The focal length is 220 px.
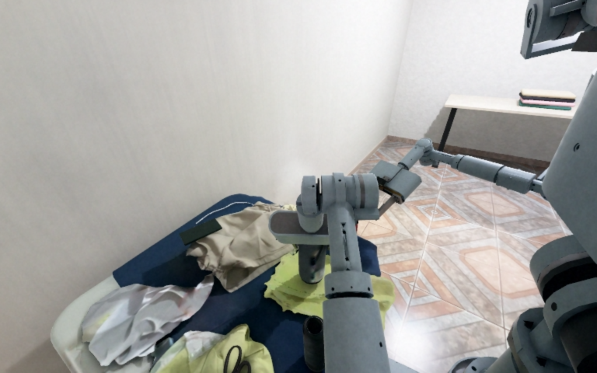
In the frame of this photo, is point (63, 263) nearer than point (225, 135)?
Yes

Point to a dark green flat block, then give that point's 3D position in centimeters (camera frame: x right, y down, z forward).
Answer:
(207, 226), at (-29.3, 12.8, 71.8)

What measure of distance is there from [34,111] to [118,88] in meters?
0.192

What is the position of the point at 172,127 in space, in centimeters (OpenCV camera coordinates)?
(-46.1, -21.4, 81.6)

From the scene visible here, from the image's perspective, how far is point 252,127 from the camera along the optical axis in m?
1.145

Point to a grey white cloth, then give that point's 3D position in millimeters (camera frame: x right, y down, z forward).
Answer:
[128,323], at (-406, 328, 536)

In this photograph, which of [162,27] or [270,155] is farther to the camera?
[270,155]

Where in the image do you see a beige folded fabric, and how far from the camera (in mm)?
(226, 247), 653 mm

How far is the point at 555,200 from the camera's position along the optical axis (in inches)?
8.15

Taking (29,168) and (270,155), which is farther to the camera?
(270,155)

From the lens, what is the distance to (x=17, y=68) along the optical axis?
501mm

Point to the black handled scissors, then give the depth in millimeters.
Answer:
(238, 369), 453 millimeters

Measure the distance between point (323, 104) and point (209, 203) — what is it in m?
1.123

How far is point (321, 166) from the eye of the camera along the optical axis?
196.5 cm

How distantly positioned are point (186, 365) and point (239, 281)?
0.710 ft

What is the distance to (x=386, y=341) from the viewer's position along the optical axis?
1186 millimetres

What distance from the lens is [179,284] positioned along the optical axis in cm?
65.7

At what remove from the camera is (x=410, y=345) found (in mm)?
1168

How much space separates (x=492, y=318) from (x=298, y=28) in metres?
1.960

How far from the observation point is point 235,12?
2.926 feet

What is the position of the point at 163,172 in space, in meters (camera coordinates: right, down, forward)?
(-0.503, -0.054, 0.836)
